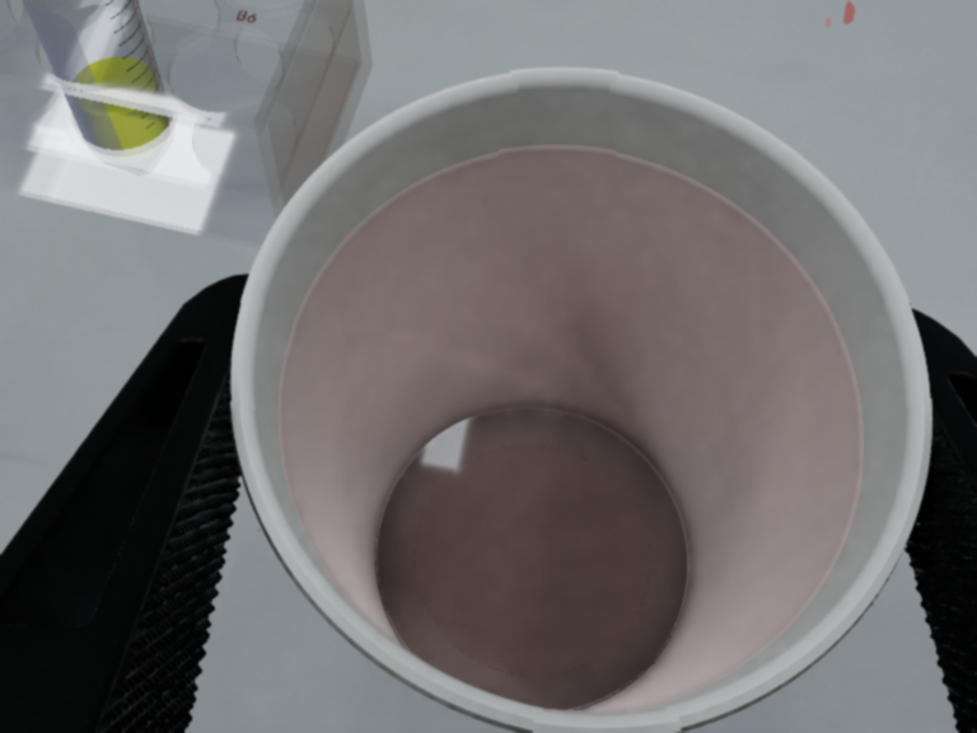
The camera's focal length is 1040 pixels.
Query: Along the line the hand is pointing, how far ahead of the fingertips does pixel (921, 83) lie in centimeters?
Result: approximately 24.2 cm
Query: You're trying to reach pixel (921, 83). Move left or right?
Result: right
Query: Where does pixel (906, 666) sit laterally compared with the fingertips in centimeters?
Result: right: 10.2 cm
